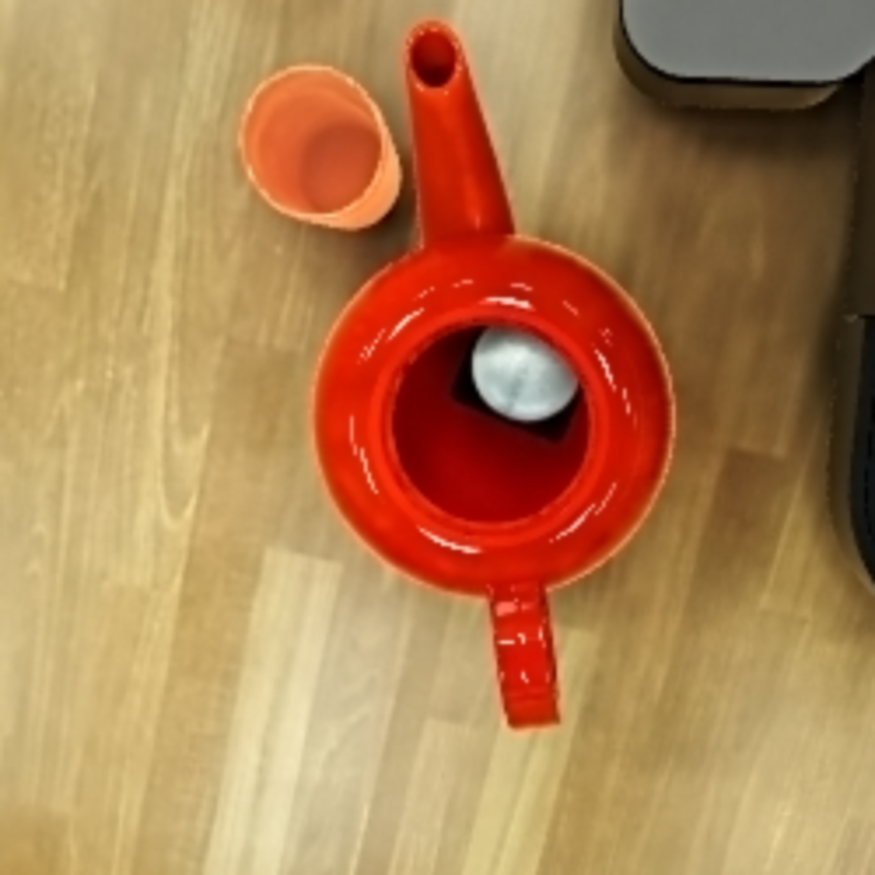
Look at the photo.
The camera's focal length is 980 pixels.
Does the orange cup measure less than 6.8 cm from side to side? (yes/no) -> yes
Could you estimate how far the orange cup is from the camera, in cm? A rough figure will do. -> 29
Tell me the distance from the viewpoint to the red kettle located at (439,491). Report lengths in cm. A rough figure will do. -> 33
